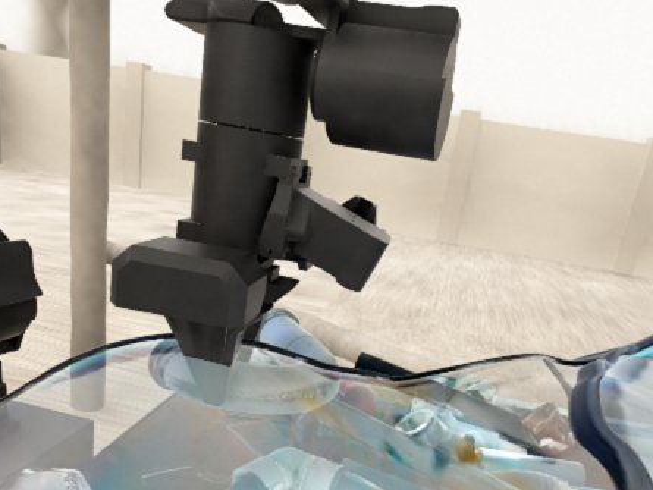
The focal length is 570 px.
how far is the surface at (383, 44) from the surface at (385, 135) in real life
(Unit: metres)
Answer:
Approx. 0.039 meters
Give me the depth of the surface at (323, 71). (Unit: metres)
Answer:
Approx. 0.285 meters
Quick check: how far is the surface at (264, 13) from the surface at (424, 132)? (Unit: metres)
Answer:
Approx. 0.101 meters
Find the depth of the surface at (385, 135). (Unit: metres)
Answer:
Approx. 0.288 meters
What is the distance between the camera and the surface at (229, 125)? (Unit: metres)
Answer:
Approx. 0.313 meters
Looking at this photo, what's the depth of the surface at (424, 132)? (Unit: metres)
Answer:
Approx. 0.279 meters
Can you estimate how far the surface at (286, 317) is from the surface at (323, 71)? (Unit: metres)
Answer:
Approx. 0.209 meters
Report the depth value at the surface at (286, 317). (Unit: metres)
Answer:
Approx. 0.440 meters
